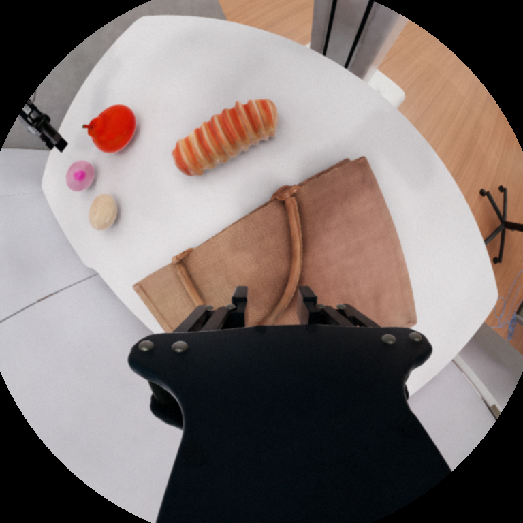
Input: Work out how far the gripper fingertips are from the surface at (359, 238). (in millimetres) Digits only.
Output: 156
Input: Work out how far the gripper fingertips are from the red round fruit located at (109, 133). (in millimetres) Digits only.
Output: 328
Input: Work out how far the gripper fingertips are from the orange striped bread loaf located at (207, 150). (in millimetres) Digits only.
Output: 186
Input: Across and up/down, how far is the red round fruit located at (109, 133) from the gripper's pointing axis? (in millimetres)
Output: left 236, up 198
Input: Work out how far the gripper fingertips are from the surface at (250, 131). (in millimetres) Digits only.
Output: 182
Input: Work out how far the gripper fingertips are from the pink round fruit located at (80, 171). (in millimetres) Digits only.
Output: 397
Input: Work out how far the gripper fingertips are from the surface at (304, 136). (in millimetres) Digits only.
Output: 219
